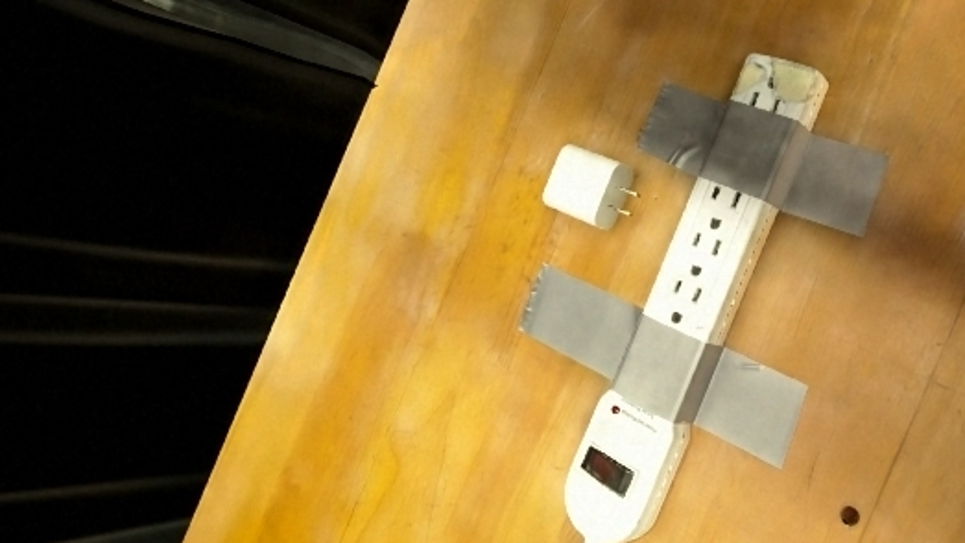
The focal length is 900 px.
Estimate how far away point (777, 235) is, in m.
0.508
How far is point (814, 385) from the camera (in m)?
0.479
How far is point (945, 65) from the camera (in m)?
0.478
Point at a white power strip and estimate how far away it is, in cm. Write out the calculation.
Position in the image: (720, 259)
Opposite edges: (681, 332), (738, 192)
Size in the image = sqrt((738 - 681)^2 + (332 - 192)^2) = 151 px
Physical size: about 8.4 cm
Depth = focal length * physical size / size in the image = 900 * 8.4 / 151 = 50.1 cm
